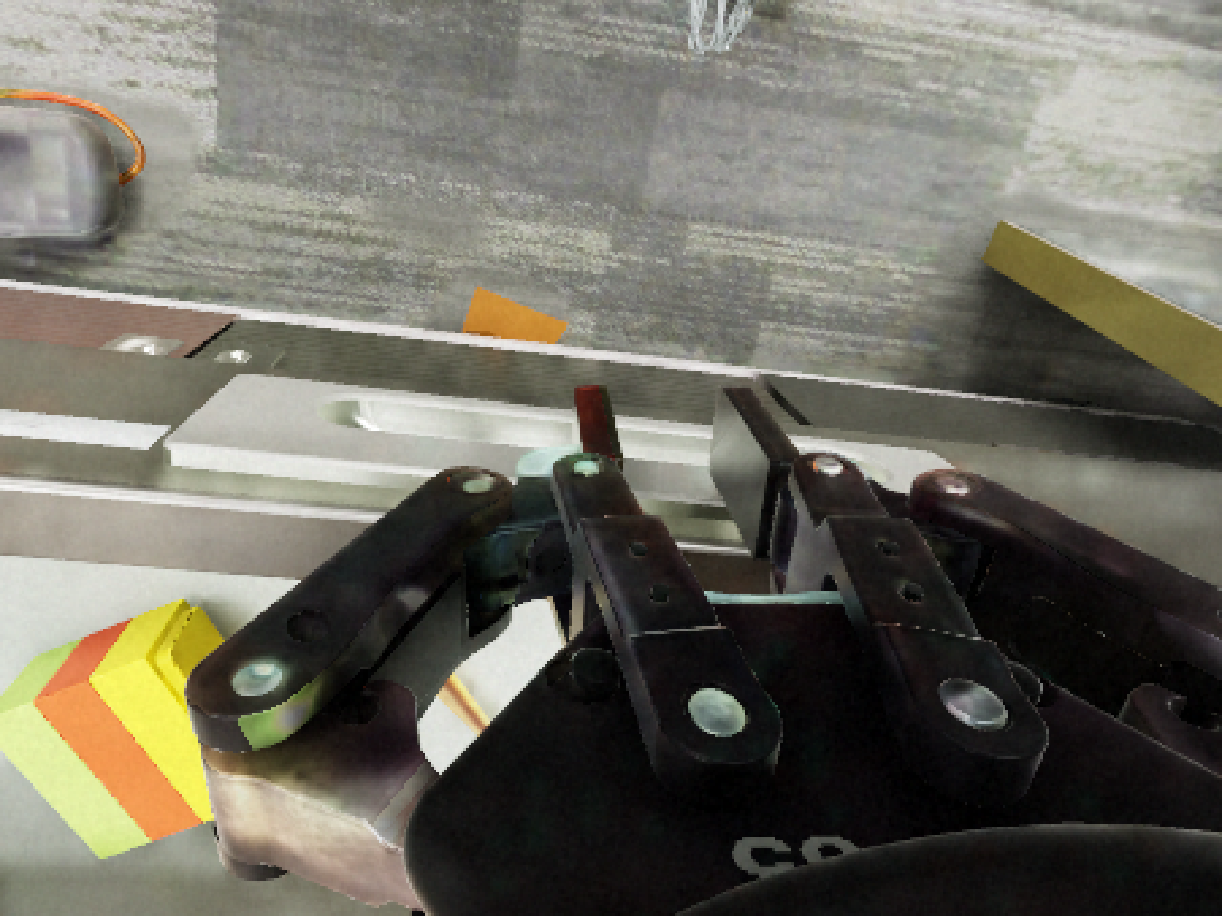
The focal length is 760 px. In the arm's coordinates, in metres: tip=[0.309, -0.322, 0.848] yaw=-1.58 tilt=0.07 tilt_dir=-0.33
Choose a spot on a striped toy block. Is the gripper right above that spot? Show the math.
Striped toy block: at (161, 808)
Going straight down, the gripper lands at: (523, 178)
Error right in the picture ≈ -0.144 m
Error up in the picture ≈ -0.144 m
Picture right, in the arm's axes = (cos(yaw), sin(yaw)) = (cos(-1.58), sin(-1.58)) = (-0.009, -1.000)
Picture up, in the arm's axes = (-sin(yaw), cos(yaw)) = (1.000, -0.009)
Move = error right × picture right + error up × picture up = -0.144 × (-0.009, -1.000) + (-0.144) × (1.000, -0.009) = (-0.143, 0.145) m
Target = tip + move = (0.309, -0.322) + (-0.143, 0.145) = (0.166, -0.177) m
Distance to move = √((-0.143)² + 0.145²) = 0.204 m
Lined up (within 0.02 m)? 0.204 ≥ 0.02, so no
